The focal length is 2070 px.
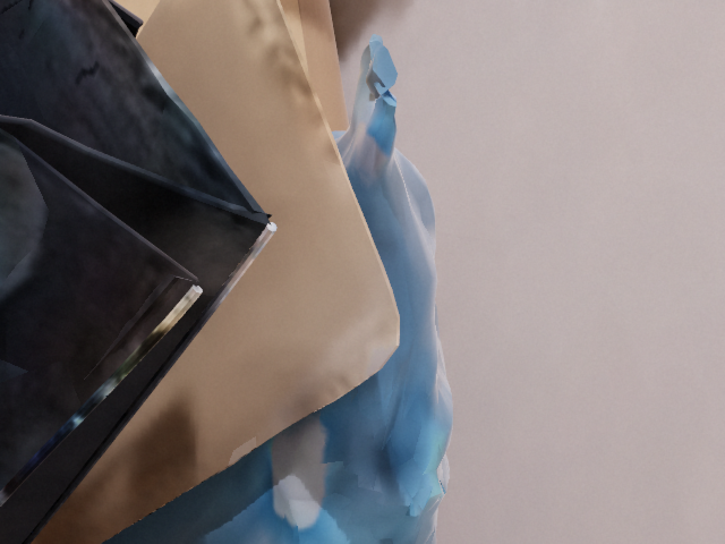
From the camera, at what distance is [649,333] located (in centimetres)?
70.7

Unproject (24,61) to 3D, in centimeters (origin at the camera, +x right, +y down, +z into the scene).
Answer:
(-8.7, -5.4, 53.6)

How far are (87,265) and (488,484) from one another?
1.134 ft

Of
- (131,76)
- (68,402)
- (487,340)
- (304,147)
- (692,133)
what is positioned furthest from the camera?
(487,340)

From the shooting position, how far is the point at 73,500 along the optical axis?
0.647 meters

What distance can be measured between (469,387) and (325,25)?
234 mm

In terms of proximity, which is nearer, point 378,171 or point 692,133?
point 378,171

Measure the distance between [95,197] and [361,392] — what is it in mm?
118

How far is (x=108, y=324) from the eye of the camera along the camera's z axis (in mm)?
469

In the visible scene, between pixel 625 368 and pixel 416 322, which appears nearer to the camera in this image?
pixel 416 322

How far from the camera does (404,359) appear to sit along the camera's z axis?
594 millimetres

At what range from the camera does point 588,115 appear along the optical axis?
0.771 meters

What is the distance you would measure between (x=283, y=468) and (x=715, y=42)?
22.9 centimetres

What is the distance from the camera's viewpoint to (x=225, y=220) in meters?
0.500

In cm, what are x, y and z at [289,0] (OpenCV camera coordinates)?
(-3.4, -12.6, 96.3)

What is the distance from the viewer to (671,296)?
0.701m

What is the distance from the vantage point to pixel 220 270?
0.513 metres

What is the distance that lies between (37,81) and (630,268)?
265 millimetres

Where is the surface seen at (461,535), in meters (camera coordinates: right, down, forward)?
(0.038, 0.100, 0.790)

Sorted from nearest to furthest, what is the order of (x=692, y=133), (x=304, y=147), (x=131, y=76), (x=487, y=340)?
1. (x=131, y=76)
2. (x=304, y=147)
3. (x=692, y=133)
4. (x=487, y=340)

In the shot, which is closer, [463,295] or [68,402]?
[68,402]

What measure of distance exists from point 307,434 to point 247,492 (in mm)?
32

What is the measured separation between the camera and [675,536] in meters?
0.671
